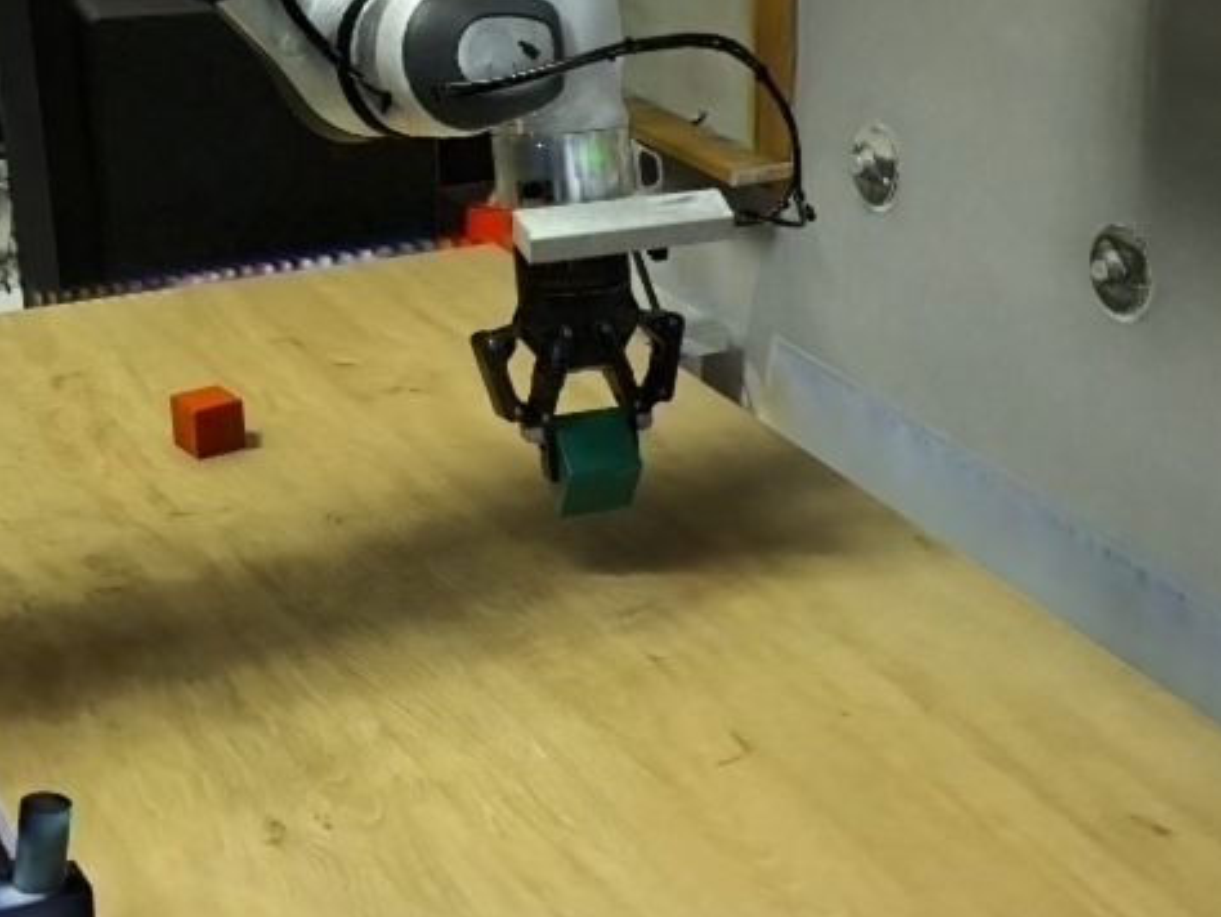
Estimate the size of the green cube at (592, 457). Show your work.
Real size ≈ 6.9 cm
Opposite edges: (586, 410), (601, 512)
Apparent size = √((601 − 586)² + (512 − 410)²) = 103 px
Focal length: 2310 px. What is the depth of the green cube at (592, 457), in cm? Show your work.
Depth = focal length × real size / apparent size = 2310 × 6.9 / 103 = 154.7 cm
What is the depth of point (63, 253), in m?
2.186
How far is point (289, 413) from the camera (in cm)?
178.0
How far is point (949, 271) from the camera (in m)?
2.160
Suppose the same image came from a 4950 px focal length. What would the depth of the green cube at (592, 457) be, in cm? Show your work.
Depth = focal length × real size / apparent size = 4950 × 6.9 / 103 = 331.6 cm
